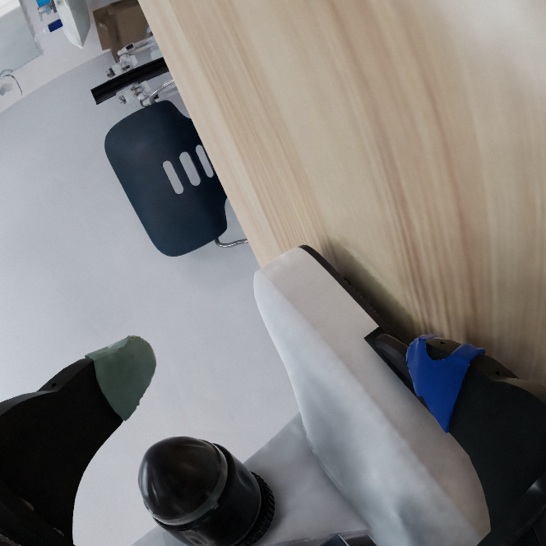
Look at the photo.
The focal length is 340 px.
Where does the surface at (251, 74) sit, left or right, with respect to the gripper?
Left.
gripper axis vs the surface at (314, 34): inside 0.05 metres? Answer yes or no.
No.
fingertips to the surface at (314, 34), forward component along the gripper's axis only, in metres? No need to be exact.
0.02 metres.
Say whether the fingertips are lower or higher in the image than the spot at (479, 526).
Higher.
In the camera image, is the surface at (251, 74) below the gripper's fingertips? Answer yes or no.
No.
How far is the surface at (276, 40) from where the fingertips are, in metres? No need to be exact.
0.12 metres.
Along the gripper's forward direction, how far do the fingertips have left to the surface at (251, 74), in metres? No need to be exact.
0.07 metres.
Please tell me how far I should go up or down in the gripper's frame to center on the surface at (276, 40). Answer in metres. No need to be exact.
0.11 metres up.
